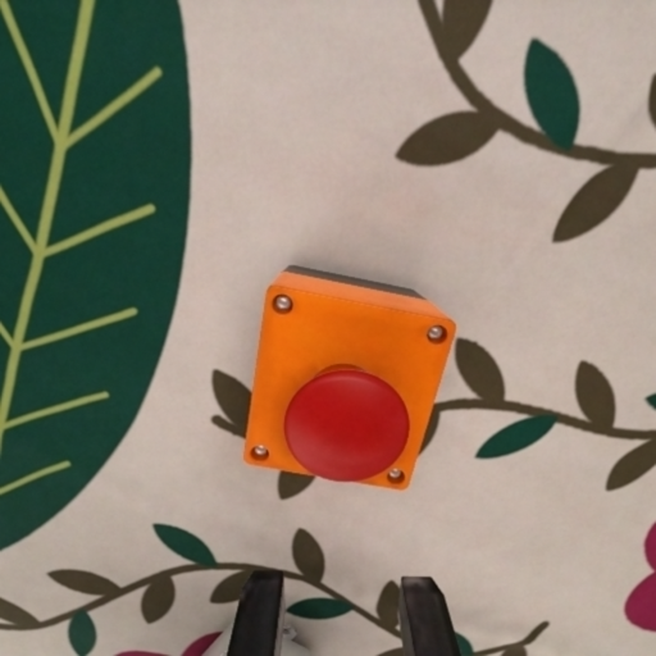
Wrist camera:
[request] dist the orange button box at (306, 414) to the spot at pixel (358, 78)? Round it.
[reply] Around 0.15 m, point to point.
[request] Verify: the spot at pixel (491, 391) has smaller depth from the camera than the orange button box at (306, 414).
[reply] No.
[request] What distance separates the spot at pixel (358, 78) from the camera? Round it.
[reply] Depth: 0.17 m.
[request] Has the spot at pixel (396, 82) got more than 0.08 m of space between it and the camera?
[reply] Yes.
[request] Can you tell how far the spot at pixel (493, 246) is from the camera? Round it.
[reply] I'd estimate 0.19 m.
